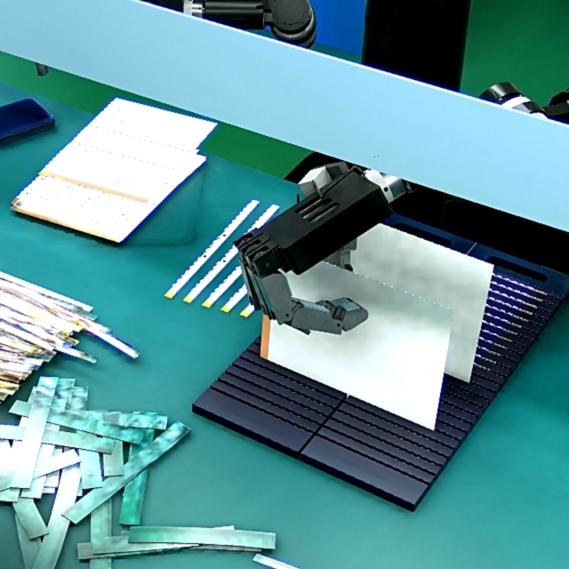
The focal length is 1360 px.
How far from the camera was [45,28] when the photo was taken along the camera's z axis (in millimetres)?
1176

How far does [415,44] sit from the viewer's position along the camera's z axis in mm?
1987

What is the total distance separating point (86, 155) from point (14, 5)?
0.762 m

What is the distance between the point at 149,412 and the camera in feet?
5.050

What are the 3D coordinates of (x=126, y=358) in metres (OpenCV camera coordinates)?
(-0.187, 0.088, 1.617)

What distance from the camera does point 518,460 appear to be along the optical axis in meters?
1.506

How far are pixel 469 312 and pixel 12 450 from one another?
531 mm

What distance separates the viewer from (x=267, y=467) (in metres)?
1.485

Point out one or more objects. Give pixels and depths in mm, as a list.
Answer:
- white strip [197,288]: 1723 mm

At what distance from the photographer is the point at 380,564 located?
1.383 meters

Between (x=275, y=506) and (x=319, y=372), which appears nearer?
(x=275, y=506)

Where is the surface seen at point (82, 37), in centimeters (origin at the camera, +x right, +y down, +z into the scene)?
(-17.2, -21.0, 116.1)

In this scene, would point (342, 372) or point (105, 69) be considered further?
point (342, 372)

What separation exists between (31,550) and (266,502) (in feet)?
0.815

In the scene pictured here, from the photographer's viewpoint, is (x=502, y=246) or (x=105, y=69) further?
(x=502, y=246)

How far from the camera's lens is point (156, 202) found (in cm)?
185.5

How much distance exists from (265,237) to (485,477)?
0.357 m

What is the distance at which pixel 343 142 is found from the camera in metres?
1.085
